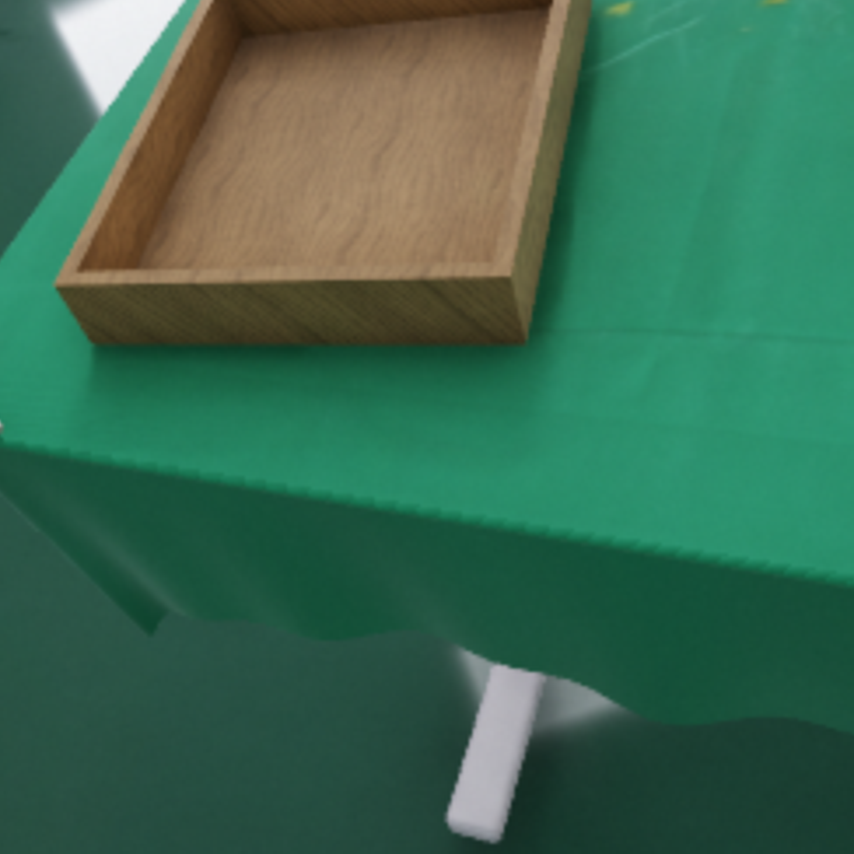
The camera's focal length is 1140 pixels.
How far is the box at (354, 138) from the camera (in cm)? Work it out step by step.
Real size ≈ 20.7 cm
Opposite edges: (130, 138), (566, 138)
Size in the image = 566 - 130 = 436 px
Distance from the camera = focal length · real size / size in the image = 1140 · 20.7 / 436 = 54.1 cm
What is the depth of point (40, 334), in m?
0.542
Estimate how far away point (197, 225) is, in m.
0.554
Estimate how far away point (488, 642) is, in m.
0.527
